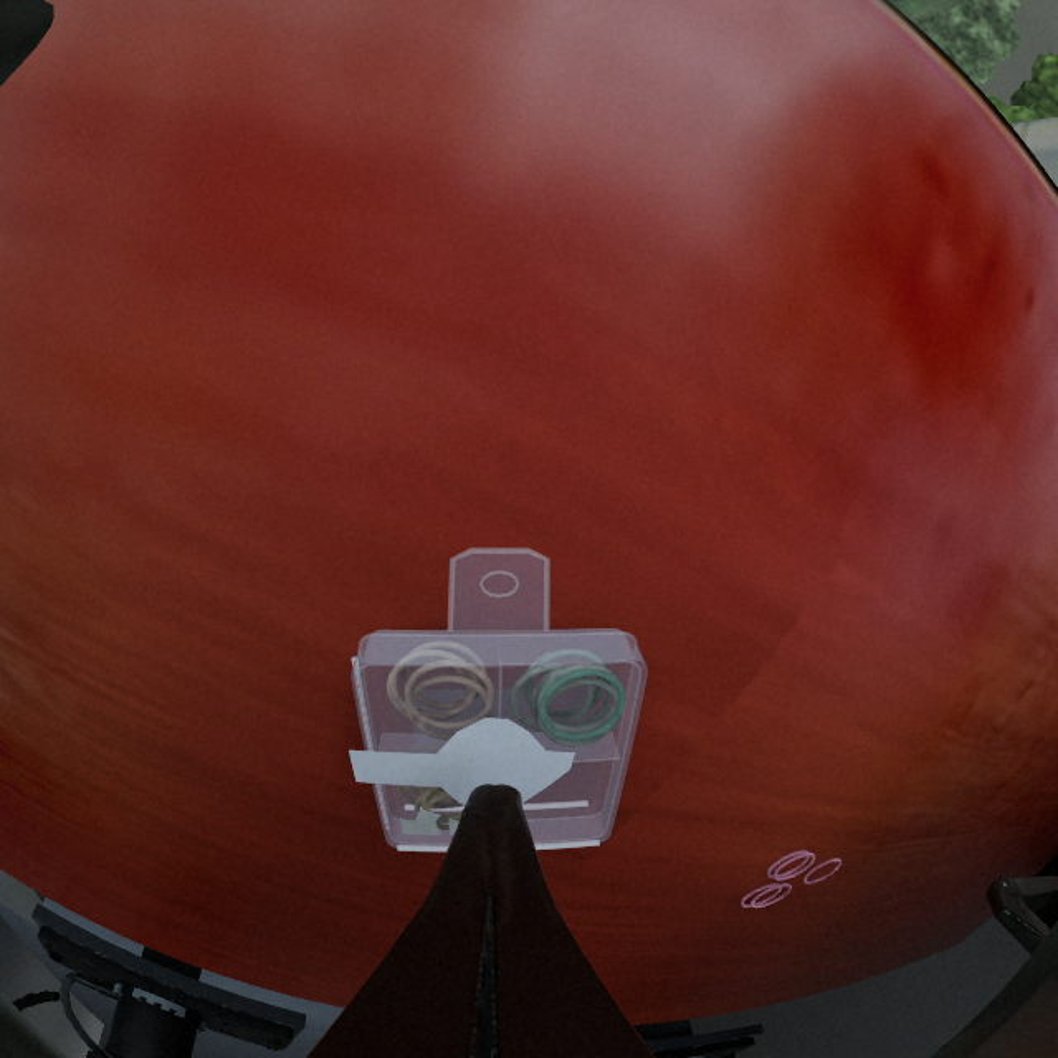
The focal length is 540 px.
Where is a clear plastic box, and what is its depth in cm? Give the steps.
Pixel: (528, 739)
Endpoints: (355, 699), (643, 699)
Span in pixels = 643 − 355 = 288 px
Physical span ≈ 6.3 cm
Distance from the camera = focal length × physical span ÷ span in pixels = 540 × 6.3 ÷ 288 = 11.8 cm
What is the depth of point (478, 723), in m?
0.114
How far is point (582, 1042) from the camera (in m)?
0.036
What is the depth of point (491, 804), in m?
0.083
